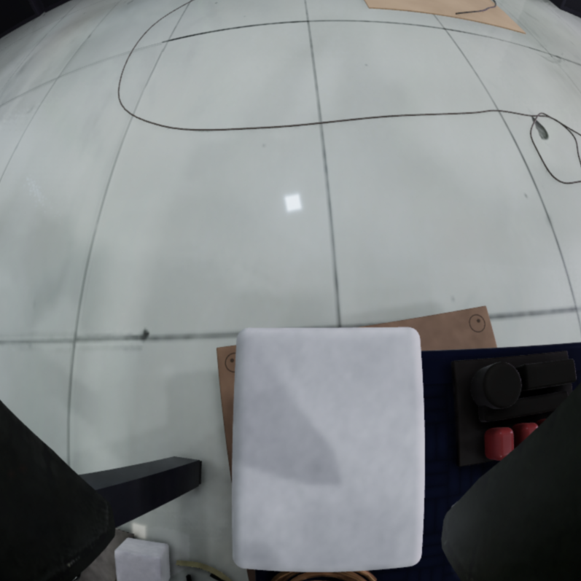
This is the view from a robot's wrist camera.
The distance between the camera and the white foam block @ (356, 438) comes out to 10.3 centimetres.
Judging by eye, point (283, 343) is 11.6 centimetres from the camera.
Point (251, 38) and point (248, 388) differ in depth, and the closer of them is point (248, 388).
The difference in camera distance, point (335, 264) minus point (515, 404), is 43.6 centimetres.
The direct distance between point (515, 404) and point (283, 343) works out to 13.1 centimetres.
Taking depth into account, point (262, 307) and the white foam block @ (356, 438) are 46.5 centimetres apart.
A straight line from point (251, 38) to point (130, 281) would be 85.7 centimetres long.
